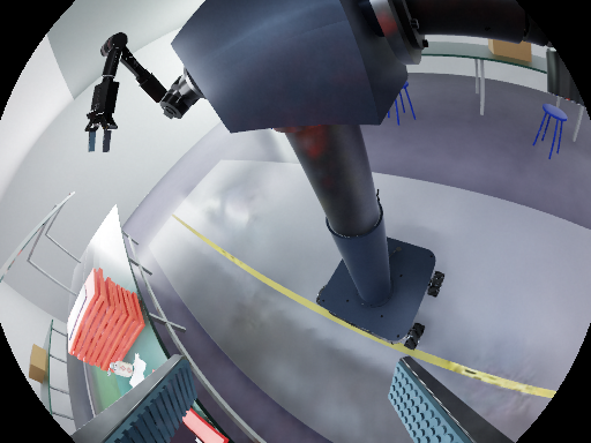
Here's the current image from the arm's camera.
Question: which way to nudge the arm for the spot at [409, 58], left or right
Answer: right

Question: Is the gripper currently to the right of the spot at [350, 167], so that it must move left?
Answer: No

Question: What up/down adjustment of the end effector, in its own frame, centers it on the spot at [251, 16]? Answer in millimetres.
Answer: 301 up

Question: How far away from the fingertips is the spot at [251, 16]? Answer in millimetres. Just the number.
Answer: 311

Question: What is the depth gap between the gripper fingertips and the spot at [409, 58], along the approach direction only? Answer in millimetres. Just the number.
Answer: 54

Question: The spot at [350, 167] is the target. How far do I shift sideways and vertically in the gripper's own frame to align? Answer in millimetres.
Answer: 99 to the right, 180 up

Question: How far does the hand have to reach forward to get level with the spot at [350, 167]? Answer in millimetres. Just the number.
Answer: 275

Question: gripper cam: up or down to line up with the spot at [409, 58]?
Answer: up

